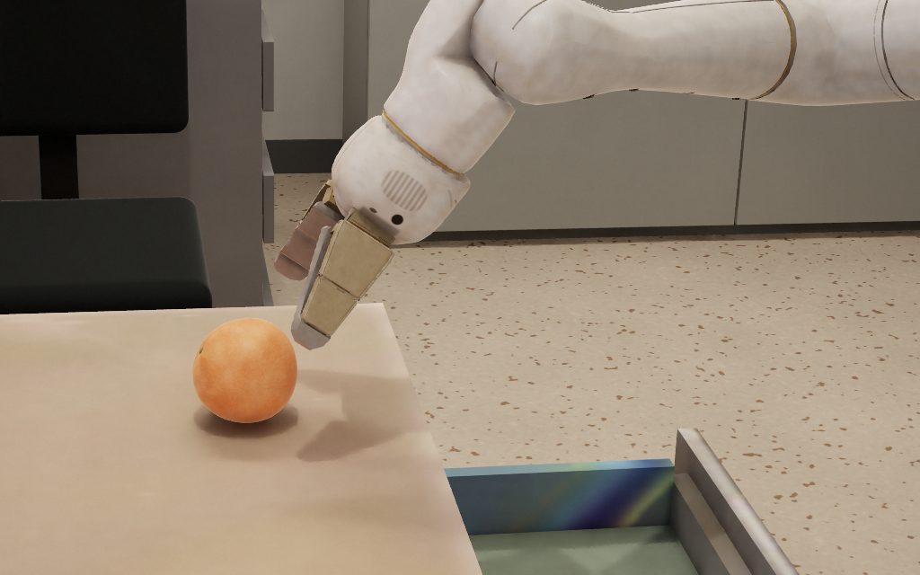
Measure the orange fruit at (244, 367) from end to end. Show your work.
Physical span ≈ 7.8 cm
Edge pixels: (244, 318), (244, 423)
Span in pixels = 423 - 318 = 105 px
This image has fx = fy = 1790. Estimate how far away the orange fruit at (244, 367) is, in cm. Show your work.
Depth = focal length × physical span / span in pixels = 1790 × 7.8 / 105 = 133.0 cm
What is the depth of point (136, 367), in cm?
144.4
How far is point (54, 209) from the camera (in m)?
2.79
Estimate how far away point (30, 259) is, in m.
2.58
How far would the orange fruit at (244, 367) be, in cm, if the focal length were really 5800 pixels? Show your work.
Depth = focal length × physical span / span in pixels = 5800 × 7.8 / 105 = 430.9 cm
